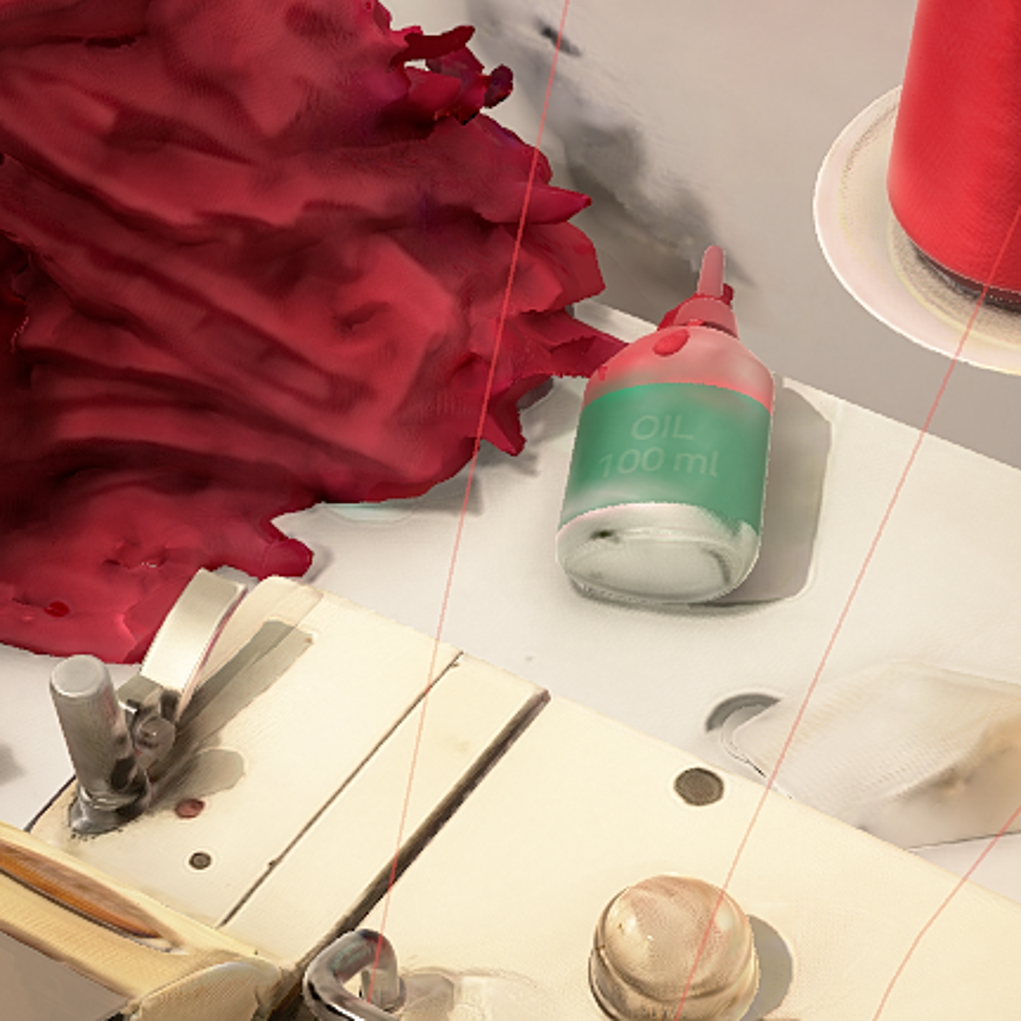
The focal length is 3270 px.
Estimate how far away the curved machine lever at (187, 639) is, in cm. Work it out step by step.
True size ~ 2.3 cm
Opposite edges: (163, 686), (221, 576)
Size in the image = sqrt((221 - 163)**2 + (686 - 576)**2) = 124 px
Distance from the camera = focal length * true size / size in the image = 3270 * 2.3 / 124 = 60.7 cm
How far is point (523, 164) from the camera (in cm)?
94.8
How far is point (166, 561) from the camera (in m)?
0.893
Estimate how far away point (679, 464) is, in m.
0.869
